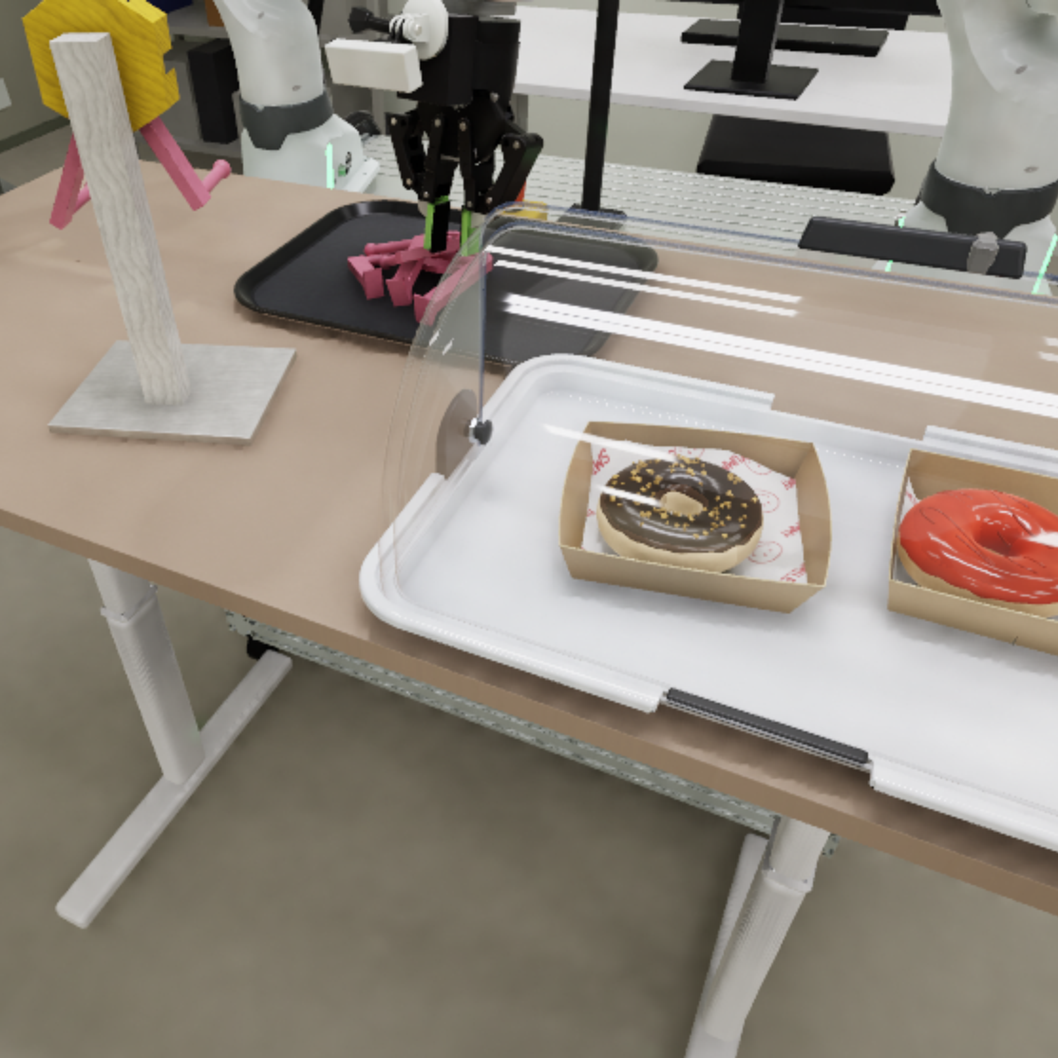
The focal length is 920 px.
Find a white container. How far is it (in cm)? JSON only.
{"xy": [899, 439], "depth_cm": 37.4}
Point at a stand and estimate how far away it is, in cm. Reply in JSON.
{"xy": [95, 56], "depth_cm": 54.4}
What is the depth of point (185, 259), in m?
0.93
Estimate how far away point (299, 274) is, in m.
0.88
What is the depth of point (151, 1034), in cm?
122.9
